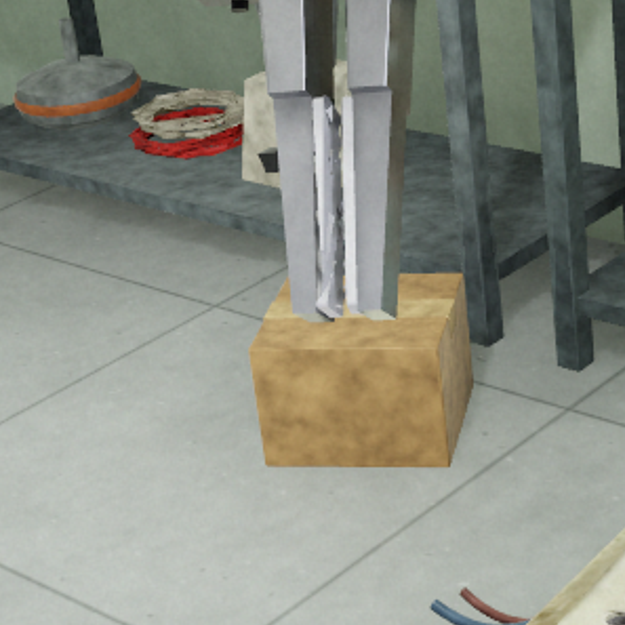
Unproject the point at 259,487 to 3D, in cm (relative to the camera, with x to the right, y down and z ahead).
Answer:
(-6.0, 20.0, 211.7)

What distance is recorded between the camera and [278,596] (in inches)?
75.24

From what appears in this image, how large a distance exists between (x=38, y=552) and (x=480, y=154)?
2.368 feet

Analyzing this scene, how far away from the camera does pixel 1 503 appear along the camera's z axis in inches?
84.77

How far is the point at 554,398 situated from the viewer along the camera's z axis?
7.296 ft

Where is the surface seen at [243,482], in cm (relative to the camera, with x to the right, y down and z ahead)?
(-8.0, 19.6, 213.1)

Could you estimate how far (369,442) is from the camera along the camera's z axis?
2.111 metres

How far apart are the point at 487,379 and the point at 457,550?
1.257 ft

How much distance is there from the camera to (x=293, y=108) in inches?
13.27

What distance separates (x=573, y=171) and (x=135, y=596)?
717mm

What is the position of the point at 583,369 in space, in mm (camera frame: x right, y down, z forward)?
(335, 70, 2283)

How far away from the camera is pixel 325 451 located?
6.984 ft

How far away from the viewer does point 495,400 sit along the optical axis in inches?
88.06

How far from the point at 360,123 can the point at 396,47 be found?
0.052ft

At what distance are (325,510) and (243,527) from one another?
9.3 centimetres

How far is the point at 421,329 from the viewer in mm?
2083

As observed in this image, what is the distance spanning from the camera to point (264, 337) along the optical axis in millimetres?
2113

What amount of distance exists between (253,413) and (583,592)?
71.94 inches
